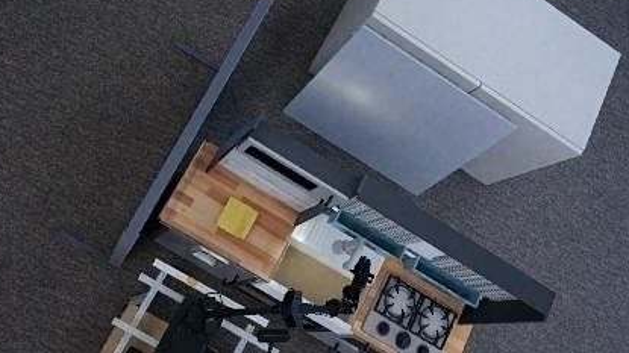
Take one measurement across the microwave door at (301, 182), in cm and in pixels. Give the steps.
Physical size ≈ 31.5 cm
Opposite edges: (240, 145), (336, 204)
Apparent size = √((336 - 240)² + (204 - 145)²) = 113 px
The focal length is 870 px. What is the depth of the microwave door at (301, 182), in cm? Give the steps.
Distance = focal length × physical size / apparent size = 870 × 31.5 / 113 = 242.5 cm
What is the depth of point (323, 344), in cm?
325.0
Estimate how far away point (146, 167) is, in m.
3.179
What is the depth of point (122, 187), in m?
3.128
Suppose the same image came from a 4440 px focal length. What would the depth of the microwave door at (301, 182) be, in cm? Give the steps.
Distance = focal length × physical size / apparent size = 4440 × 31.5 / 113 = 1237.7 cm
